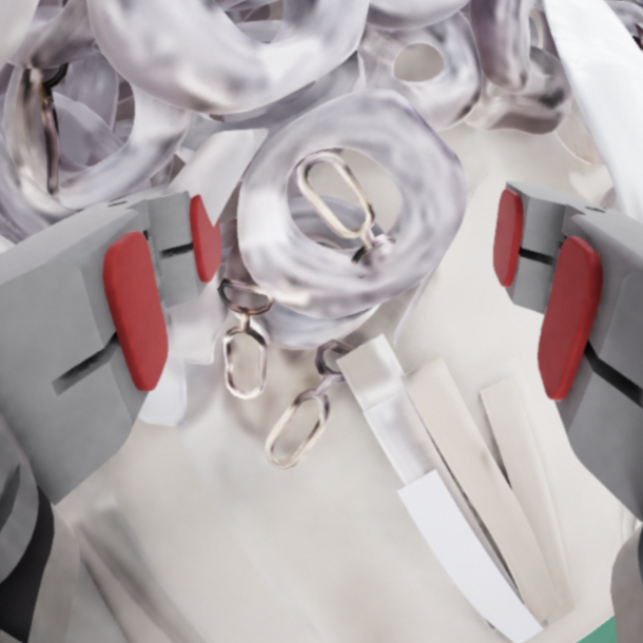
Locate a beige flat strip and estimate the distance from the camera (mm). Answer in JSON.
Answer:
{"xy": [523, 447], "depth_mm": 196}

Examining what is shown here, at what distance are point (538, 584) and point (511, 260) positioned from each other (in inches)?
8.51

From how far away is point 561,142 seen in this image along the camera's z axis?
0.214m

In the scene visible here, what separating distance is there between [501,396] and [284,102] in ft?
0.652

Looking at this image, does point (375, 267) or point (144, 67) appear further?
point (375, 267)

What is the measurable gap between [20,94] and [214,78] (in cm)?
8.1

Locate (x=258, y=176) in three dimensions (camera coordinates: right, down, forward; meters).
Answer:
(-0.024, -0.054, 0.134)

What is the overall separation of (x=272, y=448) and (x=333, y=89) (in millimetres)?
179

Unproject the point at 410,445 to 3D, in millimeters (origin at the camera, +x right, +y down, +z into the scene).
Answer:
(43, 60, 175)

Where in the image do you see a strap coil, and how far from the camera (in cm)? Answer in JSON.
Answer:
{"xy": [386, 265], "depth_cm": 15.6}

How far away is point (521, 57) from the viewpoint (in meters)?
0.155

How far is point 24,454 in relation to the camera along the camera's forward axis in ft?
0.140

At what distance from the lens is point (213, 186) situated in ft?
0.373

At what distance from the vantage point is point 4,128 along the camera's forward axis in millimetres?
96

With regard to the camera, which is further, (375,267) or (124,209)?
(375,267)

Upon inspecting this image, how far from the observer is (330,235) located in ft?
0.630

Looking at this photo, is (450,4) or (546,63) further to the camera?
(546,63)

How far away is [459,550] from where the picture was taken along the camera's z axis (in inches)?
6.73

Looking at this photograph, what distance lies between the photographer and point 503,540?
0.173 metres
